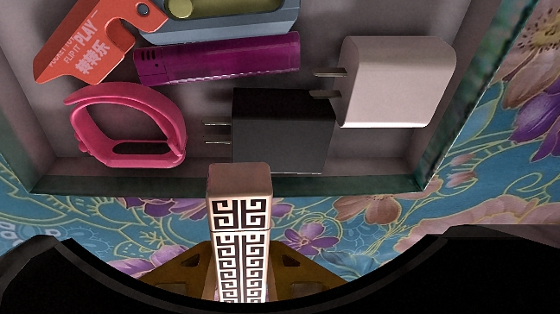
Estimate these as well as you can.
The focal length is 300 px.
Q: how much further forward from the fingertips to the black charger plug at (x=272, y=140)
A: Roughly 5.5 cm ahead of the tips.
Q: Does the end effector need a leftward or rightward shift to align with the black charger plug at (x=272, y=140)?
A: right
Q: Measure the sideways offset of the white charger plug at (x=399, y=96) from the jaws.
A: Just about 7.2 cm right.
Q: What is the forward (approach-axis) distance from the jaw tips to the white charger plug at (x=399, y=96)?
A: Still 5.6 cm.
